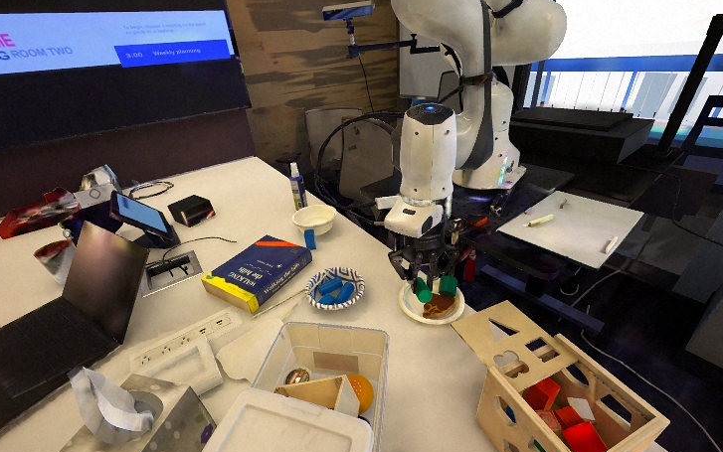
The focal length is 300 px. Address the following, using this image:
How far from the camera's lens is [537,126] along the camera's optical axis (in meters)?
1.134

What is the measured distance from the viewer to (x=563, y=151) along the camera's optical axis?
1.081 meters

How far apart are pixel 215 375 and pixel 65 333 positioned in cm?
44.5

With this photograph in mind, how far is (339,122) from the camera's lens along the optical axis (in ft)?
7.541

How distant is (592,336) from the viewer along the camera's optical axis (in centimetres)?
144.6

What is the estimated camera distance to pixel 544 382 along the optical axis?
46.0cm

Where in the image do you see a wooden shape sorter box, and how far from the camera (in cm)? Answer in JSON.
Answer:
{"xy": [528, 366], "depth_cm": 42.6}

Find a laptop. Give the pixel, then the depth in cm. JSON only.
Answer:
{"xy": [114, 278], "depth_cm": 70.5}

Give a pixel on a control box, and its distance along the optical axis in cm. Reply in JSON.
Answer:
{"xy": [593, 145], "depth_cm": 100.6}

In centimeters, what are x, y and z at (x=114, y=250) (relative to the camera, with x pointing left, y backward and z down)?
(61.3, -72.5, 6.2)

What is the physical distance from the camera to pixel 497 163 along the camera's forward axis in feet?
2.434

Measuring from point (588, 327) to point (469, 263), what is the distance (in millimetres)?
1091

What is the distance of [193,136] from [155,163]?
0.807 feet

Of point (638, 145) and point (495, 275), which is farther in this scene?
point (495, 275)

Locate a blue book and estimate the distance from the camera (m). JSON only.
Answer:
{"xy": [274, 268], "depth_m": 0.797}

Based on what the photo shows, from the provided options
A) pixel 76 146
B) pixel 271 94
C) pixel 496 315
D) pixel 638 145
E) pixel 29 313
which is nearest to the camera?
pixel 496 315

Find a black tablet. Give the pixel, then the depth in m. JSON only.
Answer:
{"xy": [124, 206], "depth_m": 0.948}

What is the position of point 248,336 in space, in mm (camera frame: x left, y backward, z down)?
(248, -642, 241)

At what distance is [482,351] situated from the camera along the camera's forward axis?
45.0cm

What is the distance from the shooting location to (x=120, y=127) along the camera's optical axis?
4.574ft

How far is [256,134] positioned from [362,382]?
2.019 m

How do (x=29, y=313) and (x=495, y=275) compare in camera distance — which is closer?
(x=29, y=313)

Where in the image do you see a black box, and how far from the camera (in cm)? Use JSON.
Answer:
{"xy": [201, 206], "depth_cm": 115.0}
